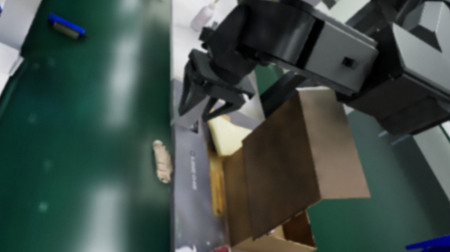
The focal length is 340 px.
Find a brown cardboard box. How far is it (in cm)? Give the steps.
Pixel: (268, 196)
Edge pixels: (230, 241), (349, 127)
Size in pixels = √((349 - 230)² + (241 - 127)²) = 165 px
Real size ≈ 29.3 cm
Distance from the camera = focal length × real size / size in pixels = 340 × 29.3 / 165 = 60.4 cm
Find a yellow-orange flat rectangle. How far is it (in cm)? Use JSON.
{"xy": [217, 194], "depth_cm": 68.5}
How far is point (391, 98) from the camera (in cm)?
46.8
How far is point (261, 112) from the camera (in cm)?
100.1
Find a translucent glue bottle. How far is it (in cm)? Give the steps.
Pixel: (205, 17)
Edge pixels: (193, 29), (209, 9)
Size in pixels = √((209 - 193)² + (29 - 9)²) = 26 px
Real size ≈ 7.6 cm
Distance from the camera = focal length × real size / size in pixels = 340 × 7.6 / 26 = 99.4 cm
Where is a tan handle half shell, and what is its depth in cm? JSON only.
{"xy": [158, 146], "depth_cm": 66.9}
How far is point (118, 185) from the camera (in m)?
0.563
